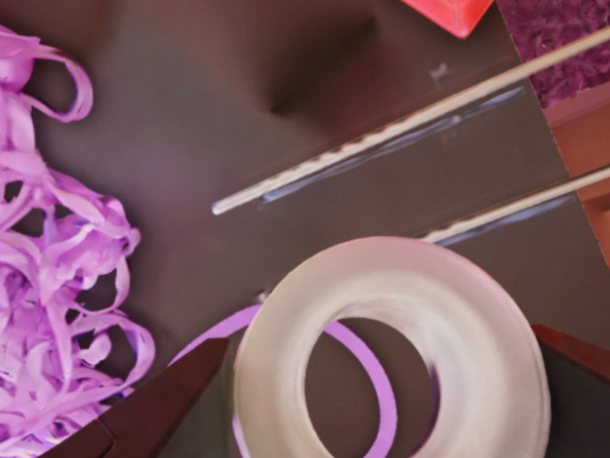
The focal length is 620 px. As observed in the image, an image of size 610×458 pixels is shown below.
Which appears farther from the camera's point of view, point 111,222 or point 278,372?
point 111,222

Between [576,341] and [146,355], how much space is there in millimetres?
259

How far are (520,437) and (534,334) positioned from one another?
1.6 cm

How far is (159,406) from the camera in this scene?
7.7 cm

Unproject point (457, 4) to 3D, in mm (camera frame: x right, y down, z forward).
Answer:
(45, -66, 186)

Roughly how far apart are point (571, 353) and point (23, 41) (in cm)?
28.8

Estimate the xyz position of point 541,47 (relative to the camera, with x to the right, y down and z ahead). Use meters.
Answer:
(0.313, -0.240, 0.830)

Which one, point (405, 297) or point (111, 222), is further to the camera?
point (111, 222)

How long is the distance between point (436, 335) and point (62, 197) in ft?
0.769

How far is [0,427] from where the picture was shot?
0.343 metres

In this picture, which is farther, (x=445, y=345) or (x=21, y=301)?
(x=21, y=301)

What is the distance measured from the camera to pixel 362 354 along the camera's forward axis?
290mm

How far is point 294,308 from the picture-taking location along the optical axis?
3.98 inches

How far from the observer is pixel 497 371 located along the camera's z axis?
9.6 centimetres

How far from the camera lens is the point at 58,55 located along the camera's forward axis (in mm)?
294

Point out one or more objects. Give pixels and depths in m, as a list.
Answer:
- tape roll (466, 437): 0.095 m
- long thin beige rod (522, 70): 0.237 m

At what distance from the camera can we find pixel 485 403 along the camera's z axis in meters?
0.094

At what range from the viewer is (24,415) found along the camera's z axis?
0.341 meters
